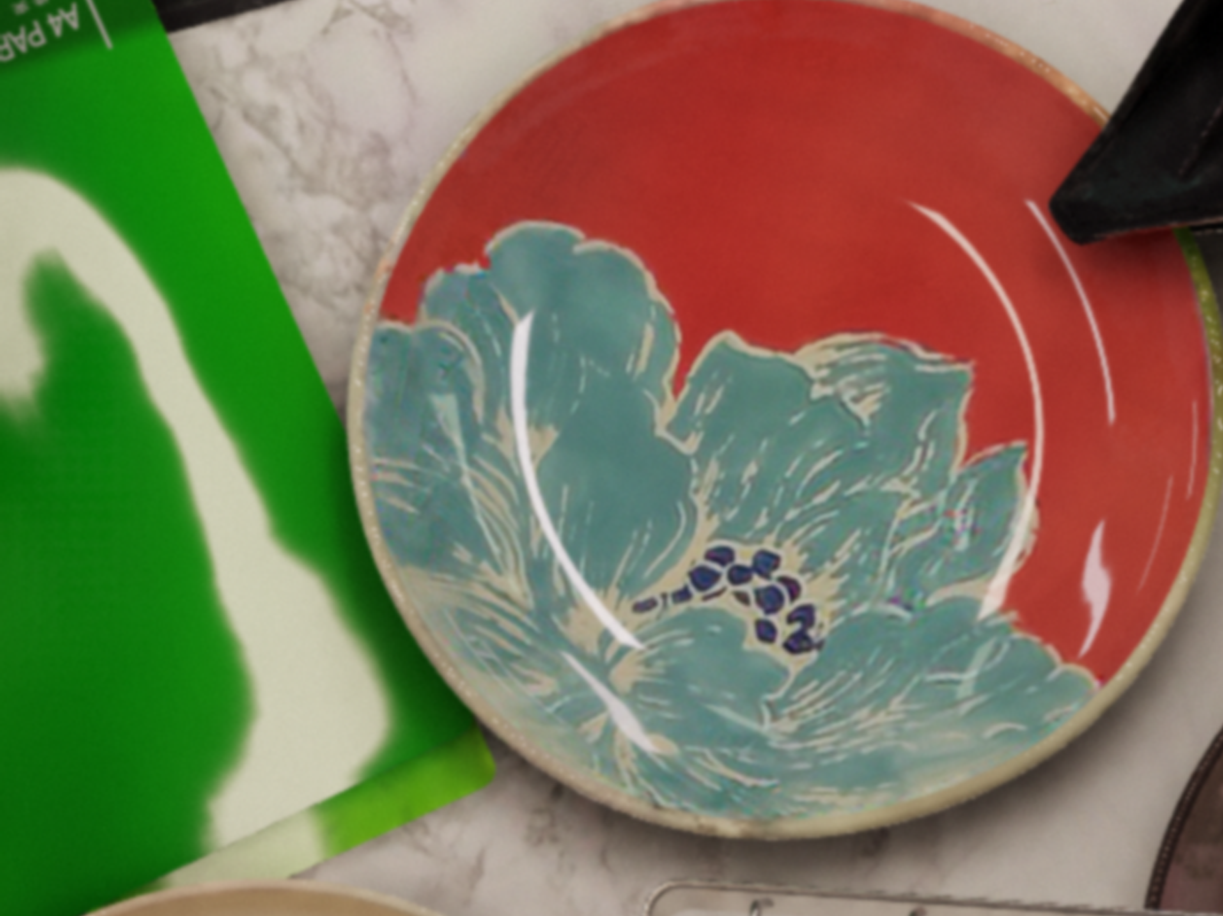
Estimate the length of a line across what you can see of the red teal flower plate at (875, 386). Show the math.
Physical size ≈ 21.8 cm
Edges: (541, 57), (1032, 766)
Size in pixels = √((1032 - 541)² + (766 - 57)²) = 862 px
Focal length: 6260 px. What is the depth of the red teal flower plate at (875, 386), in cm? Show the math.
Depth = focal length · physical size / size in pixels = 6260 · 21.8 / 862 = 158.3 cm
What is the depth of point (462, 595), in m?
1.554
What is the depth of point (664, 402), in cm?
157.5
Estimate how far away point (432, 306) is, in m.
1.572
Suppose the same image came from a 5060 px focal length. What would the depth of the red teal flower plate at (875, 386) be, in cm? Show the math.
Depth = focal length · physical size / size in pixels = 5060 · 21.8 / 862 = 128.0 cm
